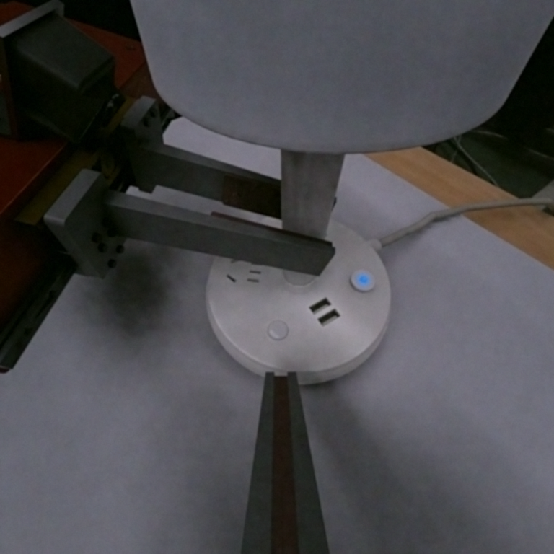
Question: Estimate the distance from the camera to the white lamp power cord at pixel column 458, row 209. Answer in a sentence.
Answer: The distance from the camera to the white lamp power cord at pixel column 458, row 209 comes out to 23.1 cm.

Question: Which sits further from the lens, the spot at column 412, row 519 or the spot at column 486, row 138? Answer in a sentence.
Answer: Checking the spot at column 486, row 138 against the spot at column 412, row 519, the farther from the camera turns out to be the spot at column 486, row 138.

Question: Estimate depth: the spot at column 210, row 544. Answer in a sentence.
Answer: In this image, the depth of the spot at column 210, row 544 is roughly 12.2 cm.

